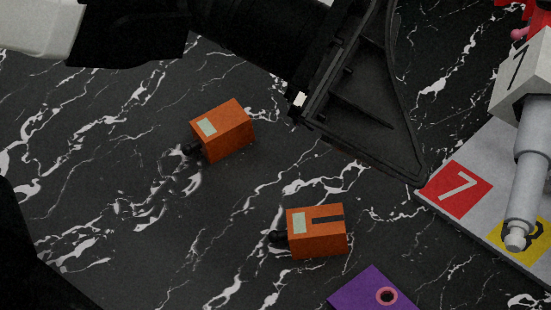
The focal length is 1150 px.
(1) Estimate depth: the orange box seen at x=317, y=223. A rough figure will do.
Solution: 91 cm
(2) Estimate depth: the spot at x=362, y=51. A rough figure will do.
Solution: 72 cm
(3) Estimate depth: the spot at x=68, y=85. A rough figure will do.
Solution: 109 cm
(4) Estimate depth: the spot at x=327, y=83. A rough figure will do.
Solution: 70 cm
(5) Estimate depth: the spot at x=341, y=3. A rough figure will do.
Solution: 72 cm
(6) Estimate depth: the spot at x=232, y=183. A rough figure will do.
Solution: 99 cm
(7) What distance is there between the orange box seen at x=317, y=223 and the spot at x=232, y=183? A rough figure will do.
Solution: 11 cm
